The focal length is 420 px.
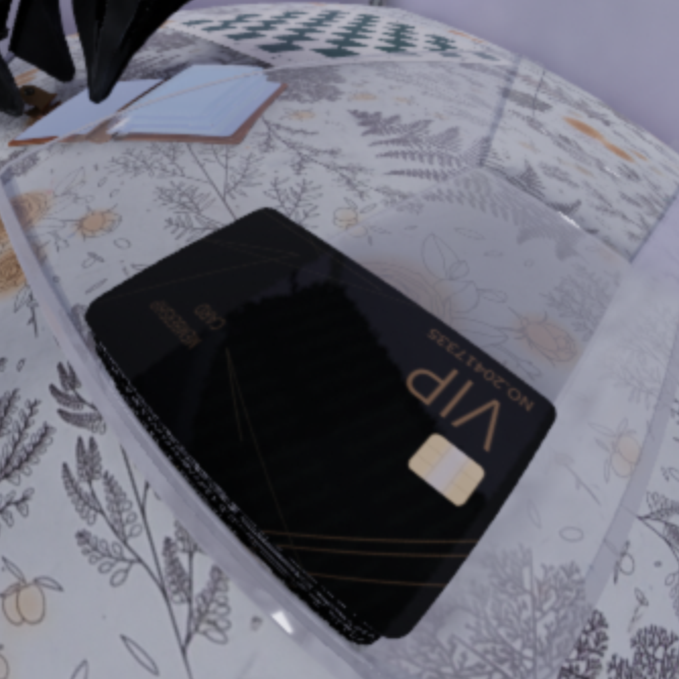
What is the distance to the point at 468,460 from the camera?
0.066 m

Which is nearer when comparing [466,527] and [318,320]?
[466,527]

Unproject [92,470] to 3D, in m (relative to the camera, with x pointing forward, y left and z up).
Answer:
(0.088, 0.061, -0.031)

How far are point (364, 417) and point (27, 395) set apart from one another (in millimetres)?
98

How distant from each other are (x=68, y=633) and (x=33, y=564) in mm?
18

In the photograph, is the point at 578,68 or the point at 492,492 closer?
the point at 492,492

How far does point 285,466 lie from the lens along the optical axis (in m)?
0.063

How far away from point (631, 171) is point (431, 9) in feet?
2.038

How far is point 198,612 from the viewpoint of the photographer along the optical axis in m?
0.071

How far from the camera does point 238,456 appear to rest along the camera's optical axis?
64mm

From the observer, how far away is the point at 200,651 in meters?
0.066

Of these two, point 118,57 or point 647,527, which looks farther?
point 118,57

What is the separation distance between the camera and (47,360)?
0.106m

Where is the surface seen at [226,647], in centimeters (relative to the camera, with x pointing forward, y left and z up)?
(6.8, 2.5, -6.1)

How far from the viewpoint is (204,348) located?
0.076 metres

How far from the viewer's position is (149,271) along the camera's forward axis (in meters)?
0.088

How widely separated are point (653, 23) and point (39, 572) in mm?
660
